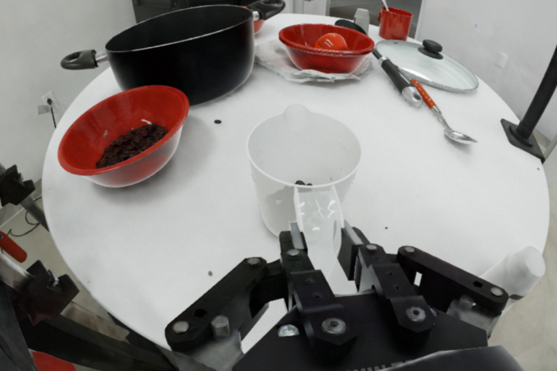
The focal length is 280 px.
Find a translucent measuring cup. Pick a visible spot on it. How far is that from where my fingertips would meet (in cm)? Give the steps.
Where the fingertips would meet: at (316, 235), depth ≈ 17.1 cm
Translucent measuring cup: at (323, 156), depth ≈ 23.9 cm
Forward = object depth - fingertip depth = 23.9 - 17.1 = 6.8 cm
Right of the fingertips ≈ 2.0 cm
Down from the fingertips ≈ -6.1 cm
Straight-line distance = √(forward² + right² + down²) = √(6.8² + 2.0² + (-6.1)²) = 9.4 cm
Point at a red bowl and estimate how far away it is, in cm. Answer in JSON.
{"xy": [133, 102], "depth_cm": 32.9}
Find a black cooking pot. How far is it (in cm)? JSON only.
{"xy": [206, 64], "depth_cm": 32.9}
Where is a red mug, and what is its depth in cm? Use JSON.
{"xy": [394, 19], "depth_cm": 52.0}
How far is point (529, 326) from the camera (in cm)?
72.3
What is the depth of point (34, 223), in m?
1.18
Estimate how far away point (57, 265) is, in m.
1.03
